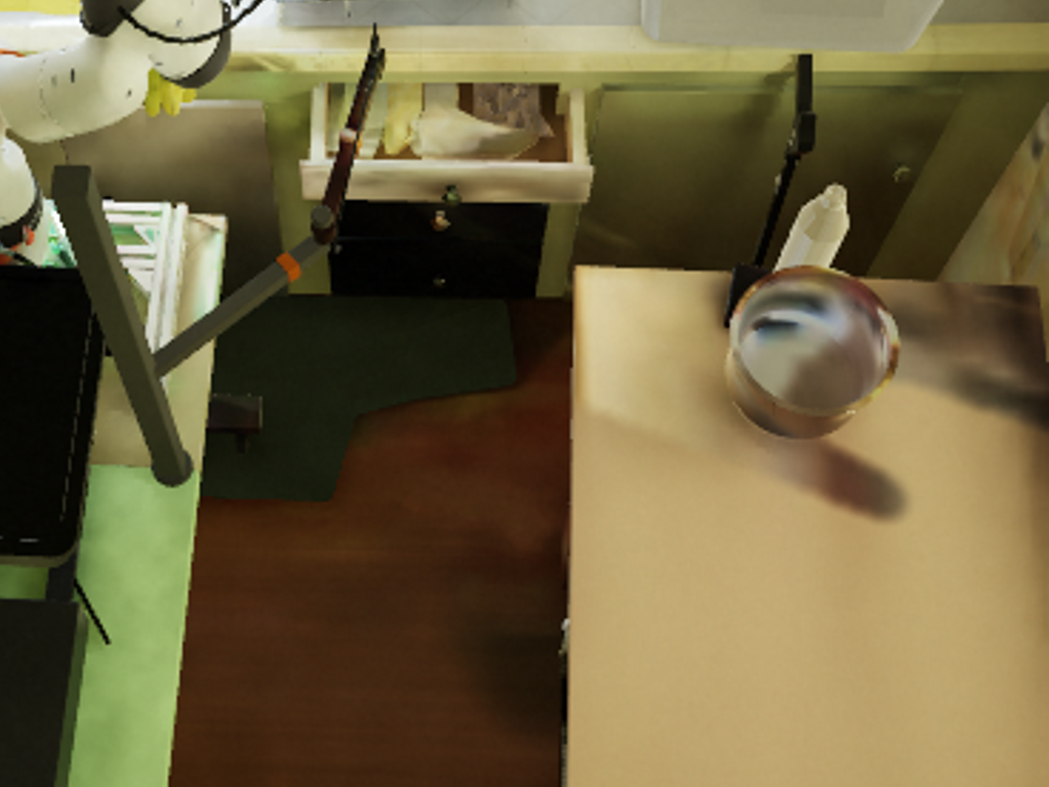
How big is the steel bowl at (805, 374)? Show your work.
Actual span ≈ 22.6 cm
Edge pixels: (813, 265), (813, 438)
Span in the image = 438 - 265 = 173 px
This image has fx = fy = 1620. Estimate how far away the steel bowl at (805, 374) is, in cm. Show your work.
Depth = focal length × actual span / span in the image = 1620 × 22.6 / 173 = 211.6 cm
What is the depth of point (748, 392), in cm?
210.8
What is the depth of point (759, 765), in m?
2.003
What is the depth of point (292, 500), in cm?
317.5
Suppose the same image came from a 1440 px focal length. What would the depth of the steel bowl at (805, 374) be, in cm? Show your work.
Depth = focal length × actual span / span in the image = 1440 × 22.6 / 173 = 188.1 cm
